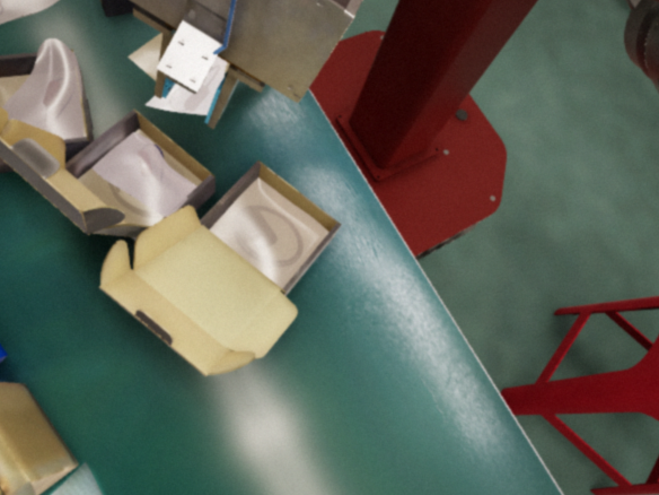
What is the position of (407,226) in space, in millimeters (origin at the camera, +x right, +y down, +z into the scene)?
(160, -42, 1033)

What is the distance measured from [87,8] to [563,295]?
1.328m

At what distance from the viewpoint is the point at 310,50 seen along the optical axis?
0.979 ft

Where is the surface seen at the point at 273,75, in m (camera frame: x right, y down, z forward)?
(-0.036, -0.110, 0.325)

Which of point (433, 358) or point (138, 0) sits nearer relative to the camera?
point (138, 0)

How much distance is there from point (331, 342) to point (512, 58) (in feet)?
5.013

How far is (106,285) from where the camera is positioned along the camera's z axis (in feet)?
1.179

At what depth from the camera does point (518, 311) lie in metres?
1.377

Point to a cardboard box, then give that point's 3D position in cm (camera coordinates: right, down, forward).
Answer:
(166,294), at (-12.6, 3.6, 38.7)

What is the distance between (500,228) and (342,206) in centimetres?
103.6

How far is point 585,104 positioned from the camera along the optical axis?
1.686 meters

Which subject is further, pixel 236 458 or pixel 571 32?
pixel 571 32

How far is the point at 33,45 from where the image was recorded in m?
0.522

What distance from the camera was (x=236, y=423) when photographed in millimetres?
440

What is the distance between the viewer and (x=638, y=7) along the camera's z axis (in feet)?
1.058

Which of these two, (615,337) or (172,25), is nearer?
(172,25)

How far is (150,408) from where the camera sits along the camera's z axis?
0.430 metres

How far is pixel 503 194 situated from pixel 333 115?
2.174ft
